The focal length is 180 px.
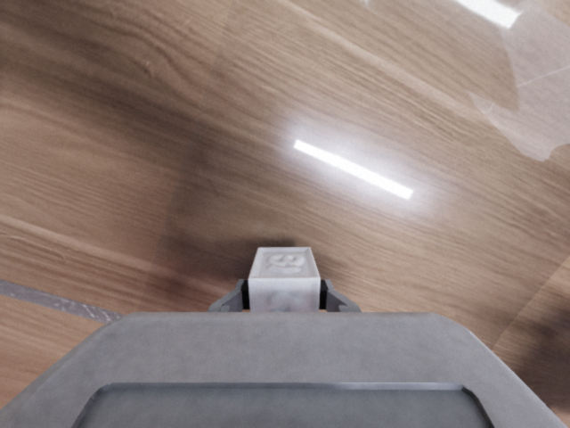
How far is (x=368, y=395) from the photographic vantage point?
6.8cm

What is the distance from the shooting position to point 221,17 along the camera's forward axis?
14.8 cm

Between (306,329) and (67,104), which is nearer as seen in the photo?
(306,329)

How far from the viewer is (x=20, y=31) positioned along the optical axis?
147 millimetres

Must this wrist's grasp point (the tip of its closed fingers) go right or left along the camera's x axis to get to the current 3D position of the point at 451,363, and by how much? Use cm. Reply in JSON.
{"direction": "right", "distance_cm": 7.3}

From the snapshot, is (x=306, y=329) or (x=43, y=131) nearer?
(x=306, y=329)

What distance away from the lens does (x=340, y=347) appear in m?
0.084

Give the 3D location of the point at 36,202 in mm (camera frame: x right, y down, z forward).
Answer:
(-253, -11, 180)

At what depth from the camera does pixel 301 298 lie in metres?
0.129

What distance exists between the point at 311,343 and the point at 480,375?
6.9cm

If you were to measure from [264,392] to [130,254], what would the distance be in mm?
207

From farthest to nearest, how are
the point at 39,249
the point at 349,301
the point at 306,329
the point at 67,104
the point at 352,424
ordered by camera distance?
the point at 39,249 > the point at 67,104 > the point at 349,301 > the point at 306,329 > the point at 352,424

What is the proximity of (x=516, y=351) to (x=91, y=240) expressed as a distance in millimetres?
548

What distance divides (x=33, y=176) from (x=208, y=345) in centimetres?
24.9

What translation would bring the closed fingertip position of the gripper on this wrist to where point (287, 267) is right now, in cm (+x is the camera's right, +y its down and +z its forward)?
(0.2, -2.3, -2.1)

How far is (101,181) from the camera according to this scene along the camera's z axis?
17.6 cm

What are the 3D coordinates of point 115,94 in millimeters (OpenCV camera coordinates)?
(-153, -108, 159)

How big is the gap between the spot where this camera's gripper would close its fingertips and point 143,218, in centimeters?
16.2

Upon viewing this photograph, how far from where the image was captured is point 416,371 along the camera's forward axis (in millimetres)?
74

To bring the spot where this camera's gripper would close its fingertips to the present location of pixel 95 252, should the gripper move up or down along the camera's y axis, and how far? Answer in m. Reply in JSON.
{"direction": "up", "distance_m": 0.022}

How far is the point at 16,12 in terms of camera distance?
14.5 centimetres

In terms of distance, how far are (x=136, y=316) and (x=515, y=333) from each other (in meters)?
0.421

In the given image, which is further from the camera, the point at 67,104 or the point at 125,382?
the point at 67,104

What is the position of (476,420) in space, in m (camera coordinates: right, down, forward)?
(0.066, 0.072, 0.061)

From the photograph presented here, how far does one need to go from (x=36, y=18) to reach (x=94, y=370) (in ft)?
0.879

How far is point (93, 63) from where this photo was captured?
0.504ft

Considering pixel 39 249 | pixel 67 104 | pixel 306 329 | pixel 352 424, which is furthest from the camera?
pixel 39 249
